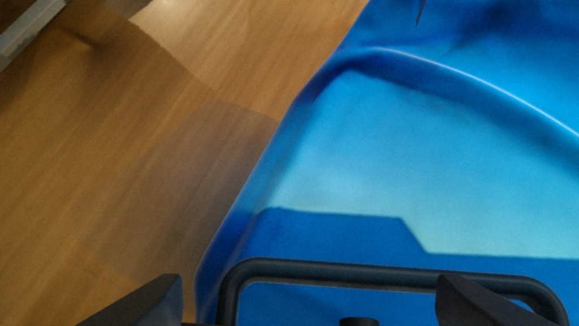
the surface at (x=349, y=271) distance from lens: 18 centimetres
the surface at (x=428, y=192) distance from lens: 37 centimetres
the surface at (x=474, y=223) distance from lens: 36 centimetres
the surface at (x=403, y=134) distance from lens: 40 centimetres
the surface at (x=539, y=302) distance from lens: 18 centimetres
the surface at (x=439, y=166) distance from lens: 38 centimetres
